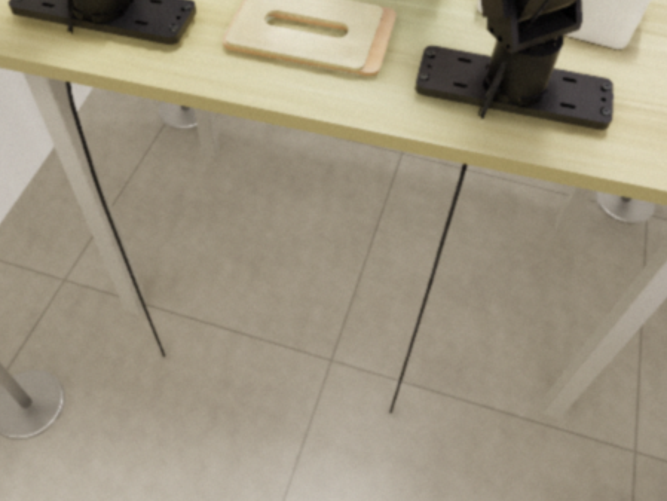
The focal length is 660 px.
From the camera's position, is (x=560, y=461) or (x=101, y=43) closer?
(x=101, y=43)

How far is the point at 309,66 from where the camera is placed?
72.3cm

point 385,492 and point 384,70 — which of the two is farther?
point 385,492

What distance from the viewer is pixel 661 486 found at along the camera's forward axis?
3.991 ft

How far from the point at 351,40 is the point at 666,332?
1.04 m

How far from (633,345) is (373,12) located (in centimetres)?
97.1

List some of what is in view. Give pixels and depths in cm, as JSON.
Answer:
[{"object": "wooden box lid", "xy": [333, 49], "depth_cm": 71.9}]

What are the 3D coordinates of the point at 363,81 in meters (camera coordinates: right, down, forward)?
(0.032, -0.181, 0.713)

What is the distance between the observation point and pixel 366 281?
1446mm

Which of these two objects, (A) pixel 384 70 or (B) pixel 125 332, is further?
(B) pixel 125 332

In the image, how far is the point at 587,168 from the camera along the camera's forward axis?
65.3 centimetres

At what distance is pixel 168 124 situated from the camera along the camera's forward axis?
1682 millimetres

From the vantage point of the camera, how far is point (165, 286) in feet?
4.65

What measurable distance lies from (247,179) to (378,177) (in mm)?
317

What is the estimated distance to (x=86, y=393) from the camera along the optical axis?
1270 mm

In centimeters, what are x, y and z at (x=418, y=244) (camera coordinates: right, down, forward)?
(19.2, -1.3, 151.0)

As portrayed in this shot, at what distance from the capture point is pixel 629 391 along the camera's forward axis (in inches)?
52.09

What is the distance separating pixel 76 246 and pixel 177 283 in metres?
0.25
